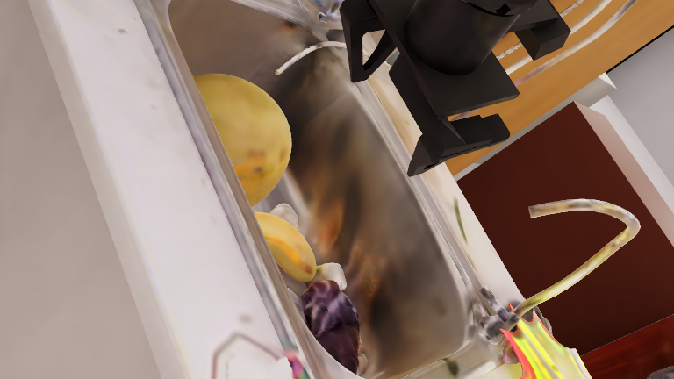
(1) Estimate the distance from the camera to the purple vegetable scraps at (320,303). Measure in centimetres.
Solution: ~76.2 cm.
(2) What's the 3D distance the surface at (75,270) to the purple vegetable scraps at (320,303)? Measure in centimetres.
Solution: ~30.8 cm.
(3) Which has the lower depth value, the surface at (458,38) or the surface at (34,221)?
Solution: The surface at (458,38).
